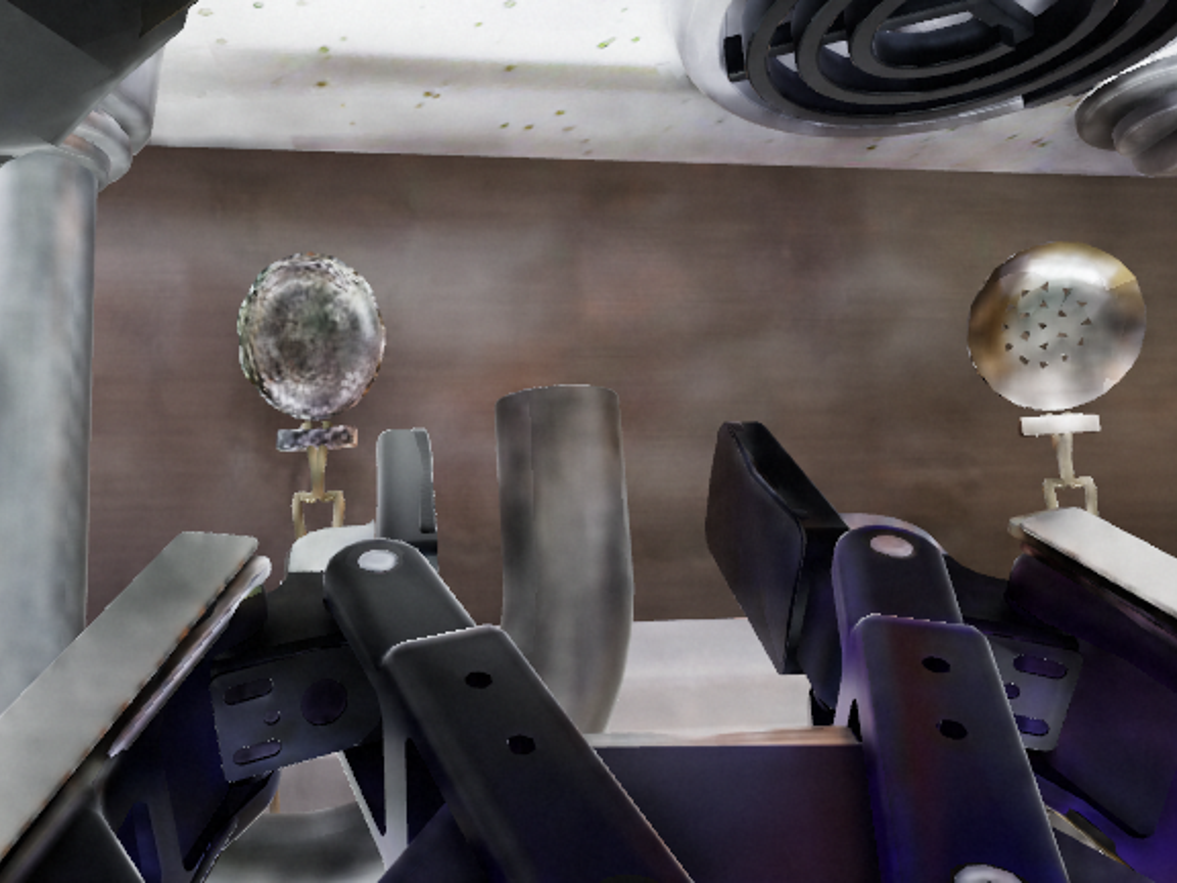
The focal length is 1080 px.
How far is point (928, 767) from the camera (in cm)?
8.6
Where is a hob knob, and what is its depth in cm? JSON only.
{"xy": [1171, 119], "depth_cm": 30.7}
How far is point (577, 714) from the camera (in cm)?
15.1
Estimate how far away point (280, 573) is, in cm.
30.2
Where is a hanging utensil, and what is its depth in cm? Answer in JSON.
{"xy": [1104, 352], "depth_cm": 28.2}
